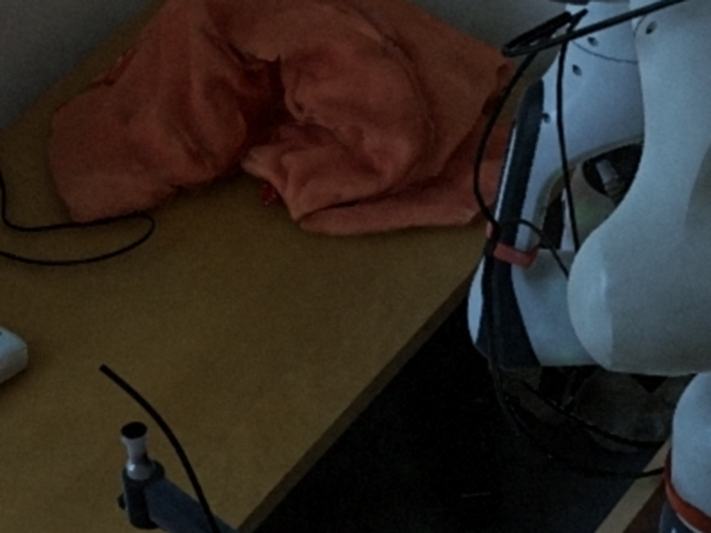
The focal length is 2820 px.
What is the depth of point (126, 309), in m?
2.402
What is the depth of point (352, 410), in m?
2.331
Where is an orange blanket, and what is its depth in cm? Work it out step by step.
Position in the image: (255, 58)
Edge pixels: (83, 94), (480, 111)
Size in the image = √((480 - 83)² + (111 - 94)²) = 397 px
Real size ≈ 36.5 cm
Distance from the camera = focal length × real size / size in the image = 2820 × 36.5 / 397 = 259.3 cm
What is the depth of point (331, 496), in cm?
257.9
